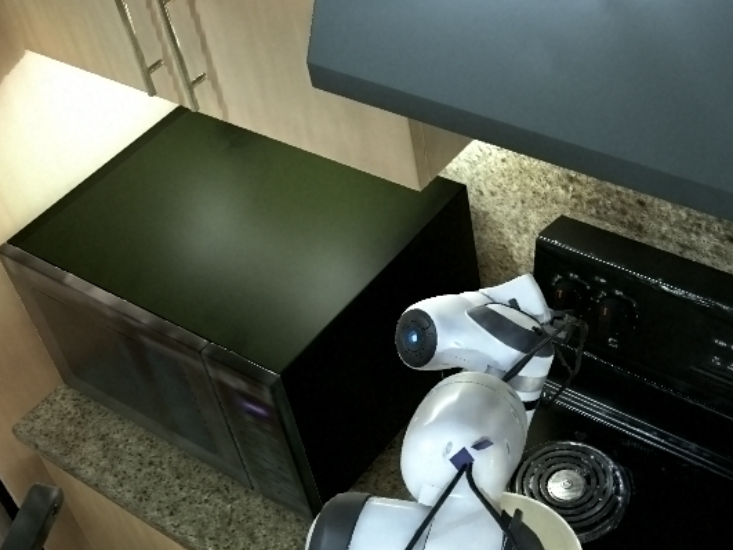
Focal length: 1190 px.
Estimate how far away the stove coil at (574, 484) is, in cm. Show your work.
Real span ≈ 14.7 cm
Opposite edges: (530, 456), (611, 508)
Span in pixels = √((611 - 530)² + (508 - 456)²) = 96 px
Distance from the camera = focal length × real span / span in pixels = 1190 × 14.7 / 96 = 182.2 cm
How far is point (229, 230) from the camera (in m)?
1.828
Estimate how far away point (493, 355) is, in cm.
135.7
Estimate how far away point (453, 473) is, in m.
1.050
